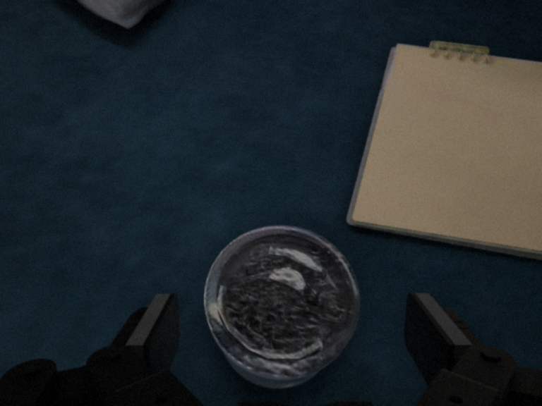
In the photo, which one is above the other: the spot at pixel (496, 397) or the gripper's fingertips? the gripper's fingertips
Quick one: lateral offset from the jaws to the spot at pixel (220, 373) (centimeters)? left by 3.0
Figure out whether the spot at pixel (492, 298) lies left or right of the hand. right
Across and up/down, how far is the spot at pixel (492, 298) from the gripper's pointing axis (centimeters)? right by 10.0 / down by 1.4
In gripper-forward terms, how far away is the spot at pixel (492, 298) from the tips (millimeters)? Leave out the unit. 38
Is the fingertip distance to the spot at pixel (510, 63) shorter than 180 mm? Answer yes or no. no
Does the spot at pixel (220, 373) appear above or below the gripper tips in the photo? below
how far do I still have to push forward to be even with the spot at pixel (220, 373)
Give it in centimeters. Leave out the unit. 1.0
